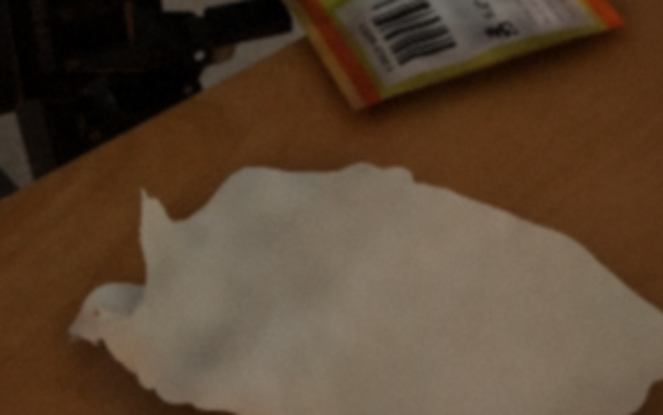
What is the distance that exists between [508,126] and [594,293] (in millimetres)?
129

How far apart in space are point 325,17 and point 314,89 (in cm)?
3.9

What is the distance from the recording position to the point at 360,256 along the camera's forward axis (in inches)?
17.84

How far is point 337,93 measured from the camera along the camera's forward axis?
562 millimetres

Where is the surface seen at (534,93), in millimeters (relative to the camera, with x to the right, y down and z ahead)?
(81, -46, 557)

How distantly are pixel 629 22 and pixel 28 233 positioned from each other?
26.4 centimetres

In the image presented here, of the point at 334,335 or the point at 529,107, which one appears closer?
the point at 334,335

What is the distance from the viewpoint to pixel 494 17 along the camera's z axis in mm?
569

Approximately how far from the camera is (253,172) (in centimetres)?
51.3

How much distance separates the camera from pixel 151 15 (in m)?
0.61

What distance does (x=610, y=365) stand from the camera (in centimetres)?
42.5

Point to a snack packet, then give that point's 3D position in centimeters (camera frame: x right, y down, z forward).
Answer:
[397, 10], at (2.7, -8.2, 57.5)

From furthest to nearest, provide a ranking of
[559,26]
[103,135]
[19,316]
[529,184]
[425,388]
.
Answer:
[103,135] > [559,26] > [529,184] > [19,316] > [425,388]

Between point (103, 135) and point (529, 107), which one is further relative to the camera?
point (103, 135)

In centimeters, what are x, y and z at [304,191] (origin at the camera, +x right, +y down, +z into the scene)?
(-1.0, -0.6, 49.3)

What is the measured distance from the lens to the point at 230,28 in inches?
23.92

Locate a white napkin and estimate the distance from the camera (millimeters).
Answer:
(518, 351), 426 millimeters

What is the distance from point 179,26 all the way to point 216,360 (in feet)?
0.71

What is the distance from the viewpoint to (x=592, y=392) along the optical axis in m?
0.42
